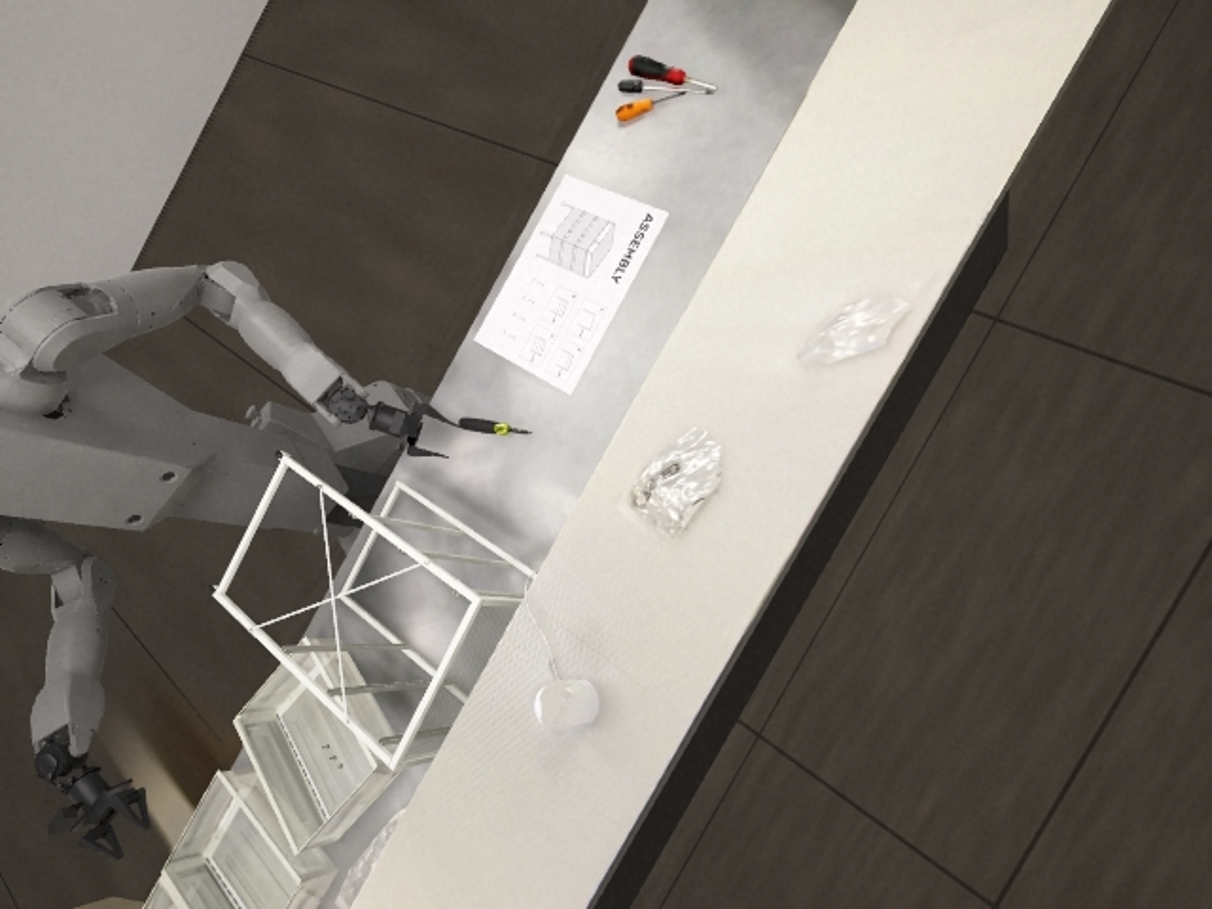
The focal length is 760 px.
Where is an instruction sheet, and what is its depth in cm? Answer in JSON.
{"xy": [561, 328], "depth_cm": 156.6}
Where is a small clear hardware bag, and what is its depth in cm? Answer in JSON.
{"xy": [671, 506], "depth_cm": 102.3}
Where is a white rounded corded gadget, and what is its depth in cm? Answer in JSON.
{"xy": [559, 695], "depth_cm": 96.6}
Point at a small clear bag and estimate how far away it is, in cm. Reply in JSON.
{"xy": [873, 315], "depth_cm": 95.6}
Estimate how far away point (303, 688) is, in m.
1.685
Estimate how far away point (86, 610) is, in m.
1.665
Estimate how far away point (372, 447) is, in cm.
219.0
